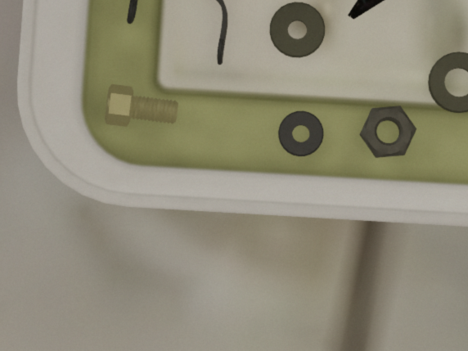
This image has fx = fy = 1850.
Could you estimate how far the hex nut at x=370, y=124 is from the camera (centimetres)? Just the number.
52.7

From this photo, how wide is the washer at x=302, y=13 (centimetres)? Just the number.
1.6

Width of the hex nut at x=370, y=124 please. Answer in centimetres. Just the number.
1.4

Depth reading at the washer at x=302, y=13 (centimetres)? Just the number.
53.1

